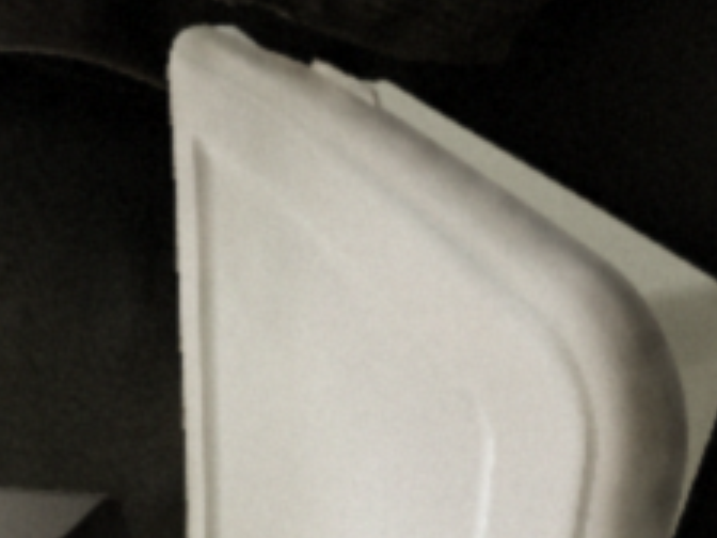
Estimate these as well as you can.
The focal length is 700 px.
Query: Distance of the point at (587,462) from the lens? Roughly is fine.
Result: About 17 cm from the camera.
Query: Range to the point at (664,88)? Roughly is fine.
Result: Looks like 30 cm.
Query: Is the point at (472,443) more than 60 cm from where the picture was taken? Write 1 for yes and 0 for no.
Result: 0
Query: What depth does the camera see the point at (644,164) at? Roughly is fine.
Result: Estimated at 32 cm.
